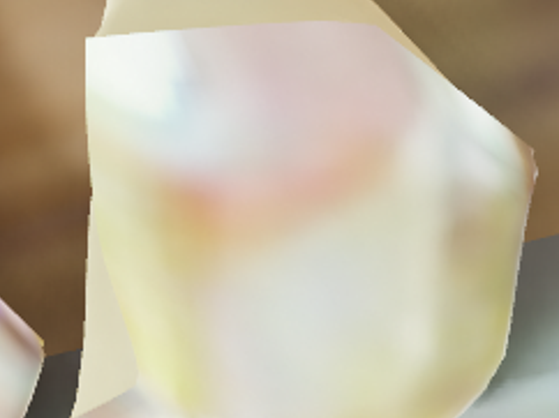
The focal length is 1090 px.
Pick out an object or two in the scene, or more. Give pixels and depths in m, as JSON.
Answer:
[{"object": "small pale yellow wrapper", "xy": [248, 84], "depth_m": 0.085}]

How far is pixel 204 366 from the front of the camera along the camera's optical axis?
0.107 m

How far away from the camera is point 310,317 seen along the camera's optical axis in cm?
10.5

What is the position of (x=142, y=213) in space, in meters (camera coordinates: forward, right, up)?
(0.092, -0.012, 0.000)

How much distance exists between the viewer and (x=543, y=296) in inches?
5.48

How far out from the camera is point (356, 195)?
0.318 feet

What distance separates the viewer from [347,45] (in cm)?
8.8

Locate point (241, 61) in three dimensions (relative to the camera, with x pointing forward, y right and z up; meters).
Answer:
(0.084, -0.003, 0.012)

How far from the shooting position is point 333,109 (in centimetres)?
8.9

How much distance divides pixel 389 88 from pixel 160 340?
3.4 cm

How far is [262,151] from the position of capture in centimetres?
8.9

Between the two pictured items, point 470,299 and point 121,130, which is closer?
point 121,130

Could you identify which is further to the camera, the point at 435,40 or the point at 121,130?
the point at 435,40

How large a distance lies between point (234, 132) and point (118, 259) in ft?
0.061

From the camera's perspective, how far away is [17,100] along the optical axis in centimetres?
14.8
